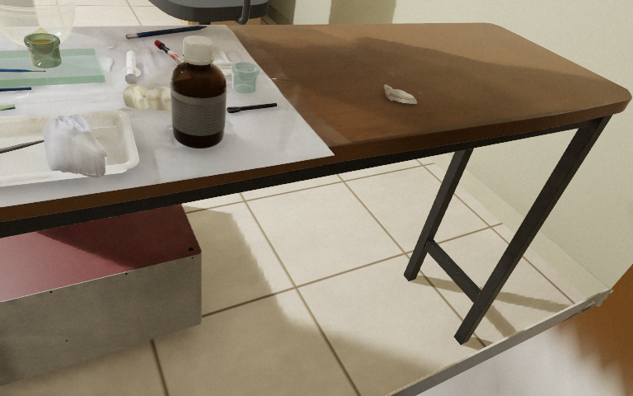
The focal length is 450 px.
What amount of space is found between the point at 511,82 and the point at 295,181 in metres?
0.458

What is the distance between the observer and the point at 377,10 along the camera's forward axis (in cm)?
216.3

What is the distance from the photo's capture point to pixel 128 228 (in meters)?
0.989

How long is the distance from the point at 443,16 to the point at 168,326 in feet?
5.086

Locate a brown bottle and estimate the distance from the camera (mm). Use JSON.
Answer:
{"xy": [206, 105], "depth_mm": 427}

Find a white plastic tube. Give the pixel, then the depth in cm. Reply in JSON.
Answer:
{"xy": [130, 77], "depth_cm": 54.0}

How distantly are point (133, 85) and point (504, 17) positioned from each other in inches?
57.71

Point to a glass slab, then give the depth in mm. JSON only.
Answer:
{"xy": [81, 59], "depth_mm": 552}

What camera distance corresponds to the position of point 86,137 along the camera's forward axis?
1.278ft

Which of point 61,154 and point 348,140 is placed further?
point 348,140

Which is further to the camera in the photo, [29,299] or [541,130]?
[29,299]

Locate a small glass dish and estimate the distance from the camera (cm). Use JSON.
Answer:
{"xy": [46, 58], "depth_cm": 51.4}

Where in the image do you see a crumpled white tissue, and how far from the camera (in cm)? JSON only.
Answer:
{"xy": [78, 139], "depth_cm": 38.5}

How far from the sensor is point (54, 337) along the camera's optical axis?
3.002ft

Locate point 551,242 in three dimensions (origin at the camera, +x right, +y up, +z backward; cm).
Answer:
(82.5, -15.5, -156.8)

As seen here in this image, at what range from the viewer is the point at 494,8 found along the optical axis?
1.601 metres

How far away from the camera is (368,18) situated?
224.1cm

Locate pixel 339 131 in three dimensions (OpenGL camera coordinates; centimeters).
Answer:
(2.8, 8.0, -54.0)

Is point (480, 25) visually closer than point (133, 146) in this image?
No

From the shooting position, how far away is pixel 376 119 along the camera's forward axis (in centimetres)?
58.0

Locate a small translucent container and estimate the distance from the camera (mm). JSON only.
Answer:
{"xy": [240, 84], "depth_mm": 565}

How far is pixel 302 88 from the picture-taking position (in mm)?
615

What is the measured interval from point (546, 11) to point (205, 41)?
4.600 feet
